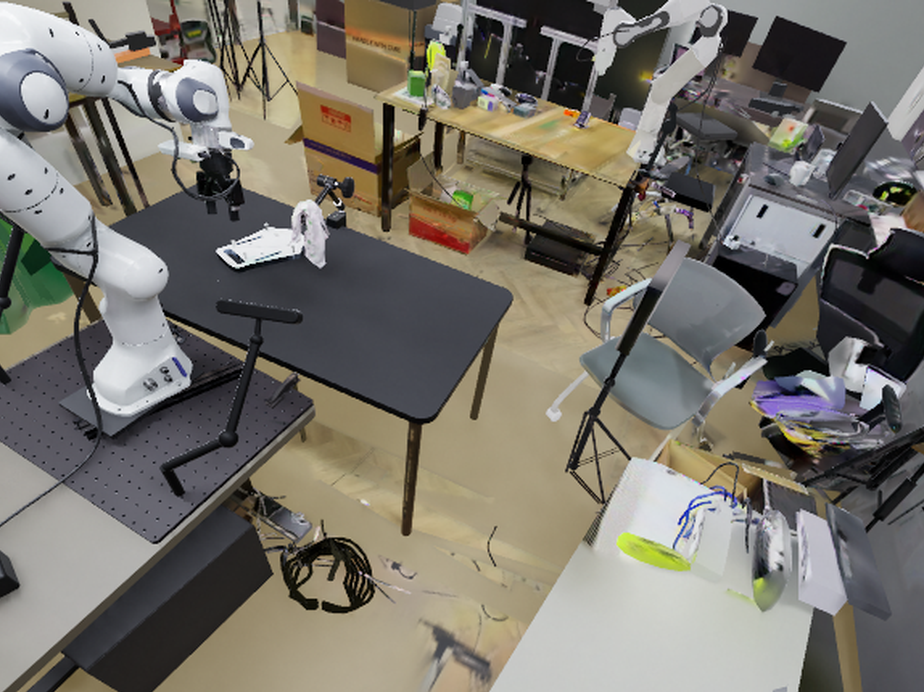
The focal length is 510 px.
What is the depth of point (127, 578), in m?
0.998
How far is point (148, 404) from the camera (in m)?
1.205
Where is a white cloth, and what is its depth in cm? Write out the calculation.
Location: (316, 218)
Endpoints: (308, 258), (312, 201)
Size in the image = sqrt((312 - 308)^2 + (258 - 201)^2) = 57 px
Actual size: about 17.5 cm
Distance = focal length * actual size / size in the image = 510 * 17.5 / 57 = 156.6 cm
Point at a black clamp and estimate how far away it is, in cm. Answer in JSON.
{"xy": [334, 218], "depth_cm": 189.1}
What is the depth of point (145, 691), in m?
1.423
